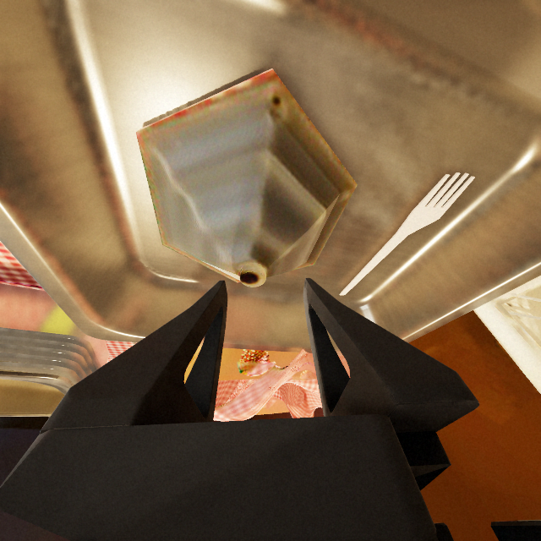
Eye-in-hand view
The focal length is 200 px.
### I need to know if the hexagonal ornament located at <239, 149> is closer than 20 centimeters to the camera. Answer yes or no.
Yes

### I need to know if the spot at pixel <135, 226> is closer than 9 centimeters to the camera. Answer yes or no.
No

### I need to know if the white fork located at <428, 214> is closer than 10 centimeters to the camera. Answer yes or no.
No

### I need to know if the spot at pixel <486, 99> is closer than 20 centimeters to the camera. Answer yes or no.
Yes

### I need to know if the spot at pixel <506, 198> is closer than 8 centimeters to the camera. Answer yes or no.
No

